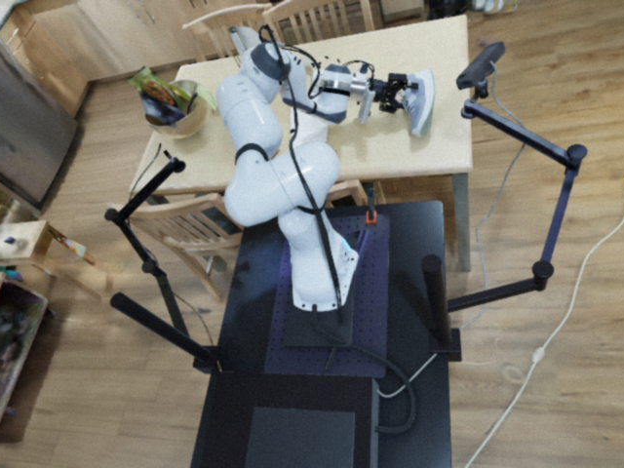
From where this photo was taken, how far away is the spot at (138,226), in m?
Answer: 1.81
In terms of distance to the camera, which is greater: the wooden chair at (202,23) or the grey sneaker at (415,100)?
Answer: wooden chair
Does the spot at (253,188) lie farther from the camera than the spot at (562,134)?
Answer: no
